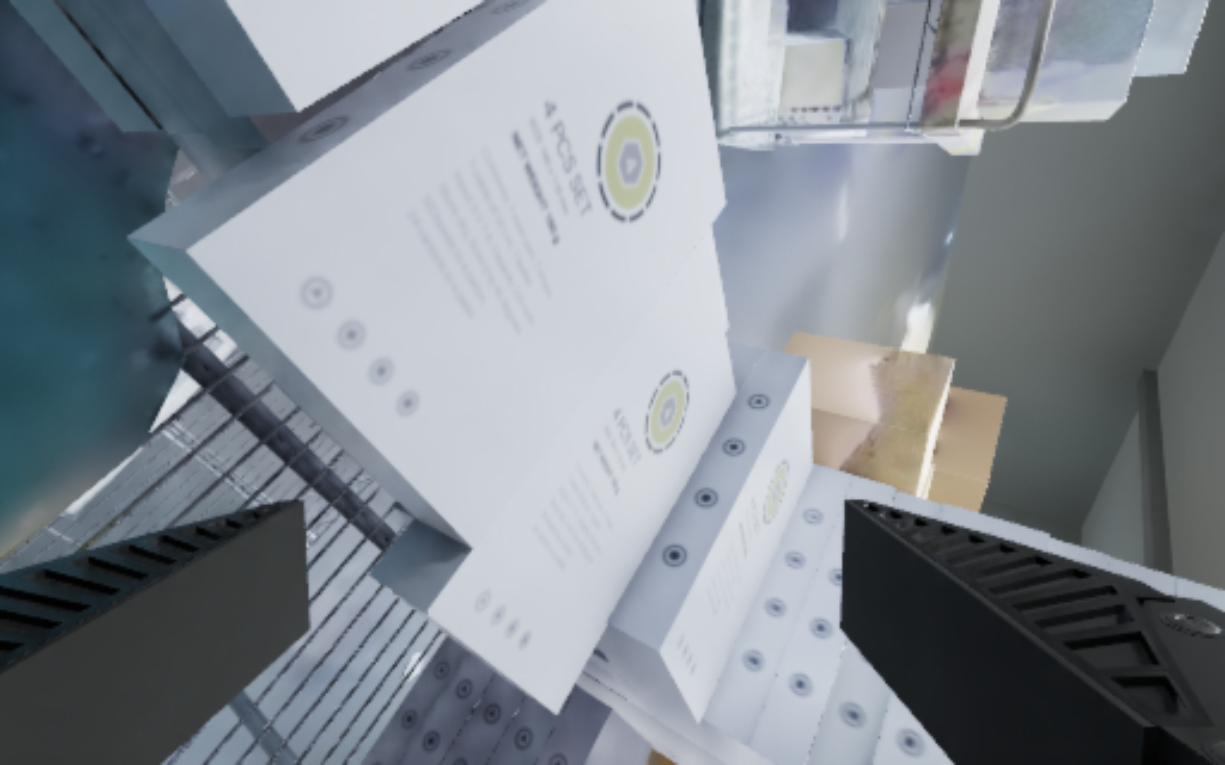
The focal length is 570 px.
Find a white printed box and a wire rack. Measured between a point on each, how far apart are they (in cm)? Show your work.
White printed box: at (733, 517), depth ≈ 29.0 cm
Wire rack: at (293, 448), depth ≈ 30.5 cm
Difference in the image plane ≈ 23.6 cm
Depth difference = 30.5 - 29.0 = 1.5 cm
Straight-line distance = sqrt(difference in the image plane^2 + depth difference^2) = sqrt(23.6^2 + 1.5^2) = 23.6 cm
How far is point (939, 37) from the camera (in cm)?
143.9
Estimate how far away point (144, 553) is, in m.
0.089
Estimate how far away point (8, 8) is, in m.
0.188
